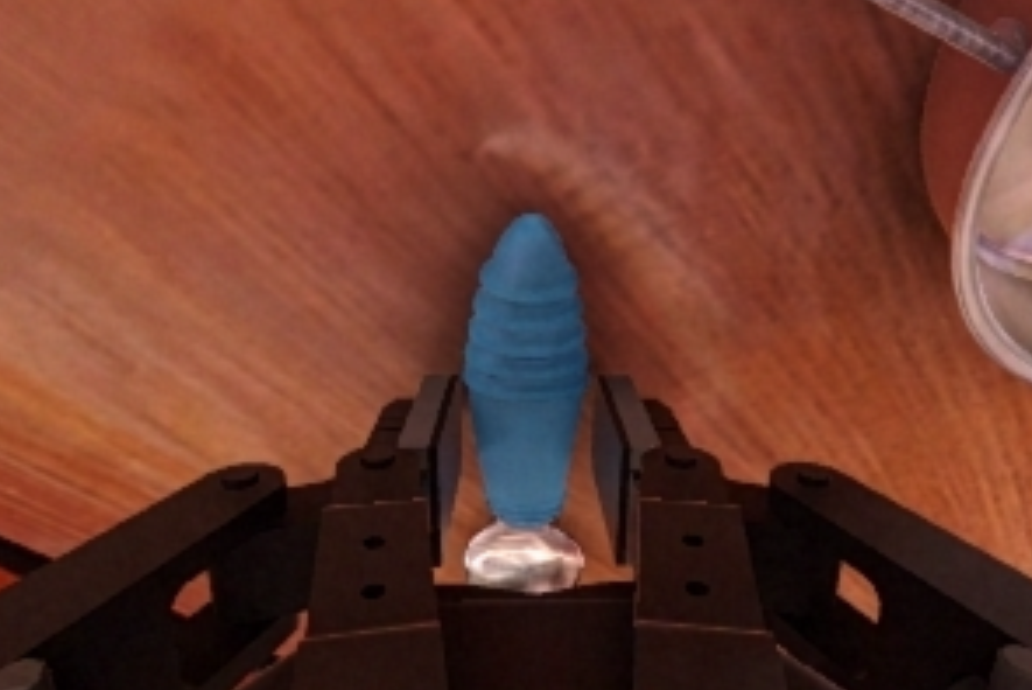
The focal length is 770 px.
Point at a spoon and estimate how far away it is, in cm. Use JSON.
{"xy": [540, 341], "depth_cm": 13.6}
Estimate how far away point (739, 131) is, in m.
0.127
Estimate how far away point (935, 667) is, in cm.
8.9
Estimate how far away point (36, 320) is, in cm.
14.9
